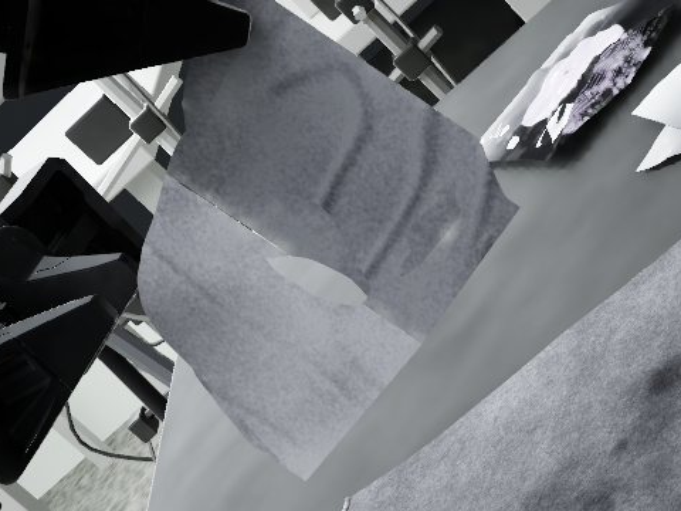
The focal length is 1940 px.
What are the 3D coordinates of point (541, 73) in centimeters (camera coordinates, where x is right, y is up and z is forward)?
(12.1, 11.0, 116.9)

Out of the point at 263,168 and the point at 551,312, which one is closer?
the point at 263,168

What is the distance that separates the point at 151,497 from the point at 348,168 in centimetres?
60.2

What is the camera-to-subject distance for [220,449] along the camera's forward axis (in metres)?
1.163

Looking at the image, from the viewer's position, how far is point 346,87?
0.627m

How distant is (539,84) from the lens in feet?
3.812

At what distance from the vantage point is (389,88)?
2.055ft

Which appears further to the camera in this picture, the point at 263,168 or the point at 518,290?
the point at 518,290

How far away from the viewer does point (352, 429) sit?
1.025 metres

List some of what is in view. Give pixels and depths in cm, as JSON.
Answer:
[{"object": "crumpled pale grey sheet", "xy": [284, 376], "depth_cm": 67.4}]

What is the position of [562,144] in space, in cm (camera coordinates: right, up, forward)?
(12.1, 6.1, 105.7)

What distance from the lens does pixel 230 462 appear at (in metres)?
1.133

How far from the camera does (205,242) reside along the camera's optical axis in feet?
2.133

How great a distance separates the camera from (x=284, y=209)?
2.100 ft

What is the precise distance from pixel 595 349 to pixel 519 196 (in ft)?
0.761

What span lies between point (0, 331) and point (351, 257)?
0.133m

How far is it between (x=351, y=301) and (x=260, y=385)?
0.496 metres

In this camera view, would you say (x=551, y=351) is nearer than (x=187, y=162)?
No
